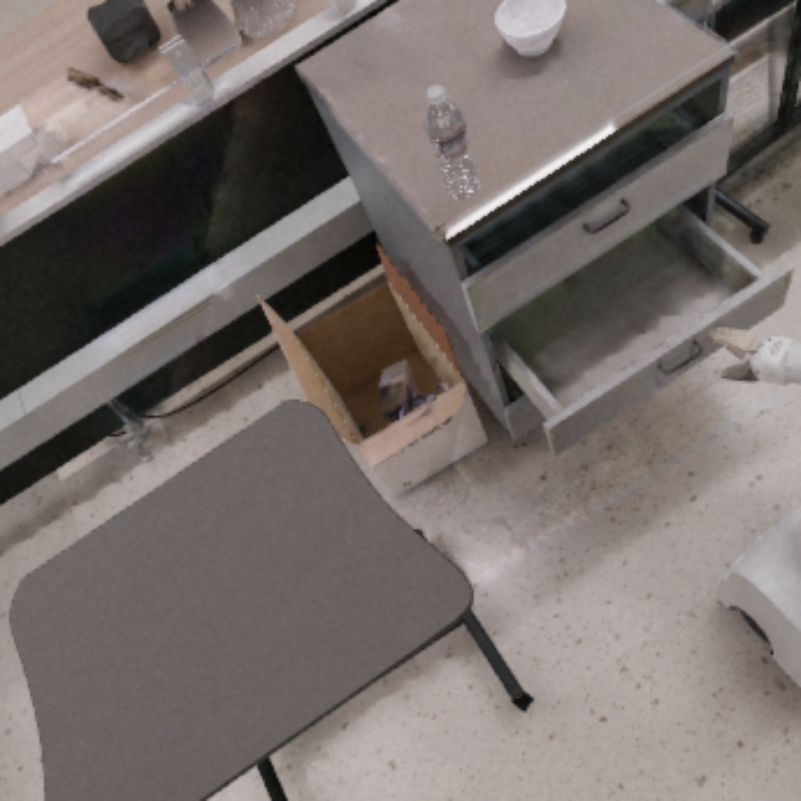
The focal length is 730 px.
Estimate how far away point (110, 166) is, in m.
1.633
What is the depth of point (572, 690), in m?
1.726
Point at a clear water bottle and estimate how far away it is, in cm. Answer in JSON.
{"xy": [439, 131], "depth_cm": 114.3}
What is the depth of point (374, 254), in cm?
226.6
